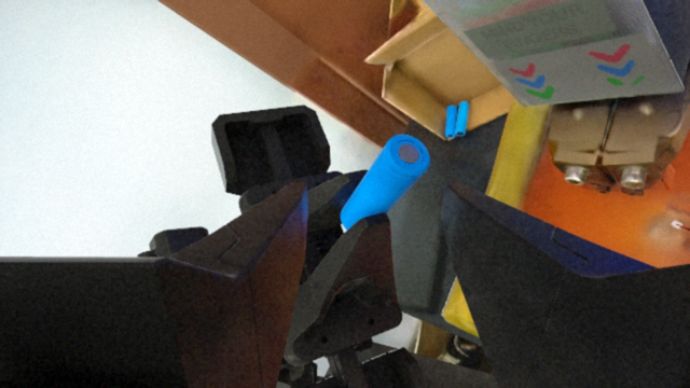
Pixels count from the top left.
Checking the spot at pixel (612, 126) against the spot at pixel (518, 269), the one with less depth is the spot at pixel (518, 269).
The spot at pixel (375, 185) sits twelve centimetres from the camera.
Relative to the camera, the spot at pixel (584, 204) sits at a depth of twenty-nine centimetres.
From the camera's viewpoint, the farther of the spot at pixel (51, 125) and the spot at pixel (547, 370) is the spot at pixel (51, 125).
The spot at pixel (518, 269) and the spot at pixel (375, 185) sit about six centimetres from each other.
The camera sees the spot at pixel (44, 209) at a depth of fifty-eight centimetres.
The distance from the spot at pixel (44, 209) to the spot at pixel (612, 126) is sixty-nine centimetres.
A straight line from the spot at pixel (584, 204) to the spot at pixel (547, 370) would be twenty-seven centimetres long.
